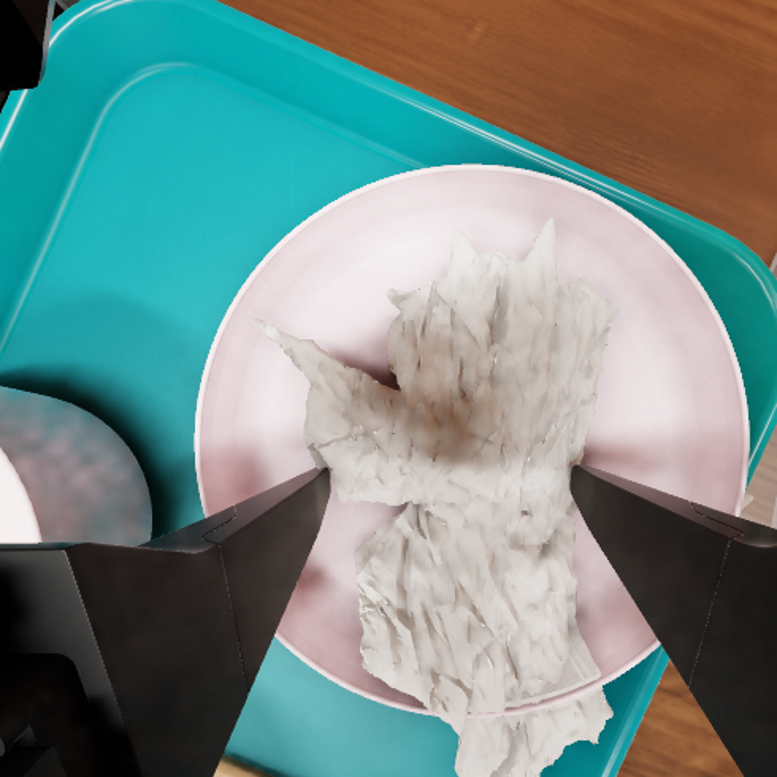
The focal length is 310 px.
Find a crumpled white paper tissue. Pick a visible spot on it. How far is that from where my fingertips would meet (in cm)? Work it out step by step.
Where the fingertips would meet: at (451, 483), depth ~ 11.0 cm
Crumpled white paper tissue: at (474, 520), depth ~ 11.1 cm
Forward = object depth - fingertip depth = 11.1 - 11.0 = 0.1 cm
Right of the fingertips ~ 0.9 cm
Down from the fingertips ~ 1.5 cm
Straight-line distance = sqrt(forward**2 + right**2 + down**2) = sqrt(0.1**2 + 0.9**2 + 1.5**2) = 1.8 cm
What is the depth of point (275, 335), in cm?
9.7
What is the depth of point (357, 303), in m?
0.123
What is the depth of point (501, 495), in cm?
10.7
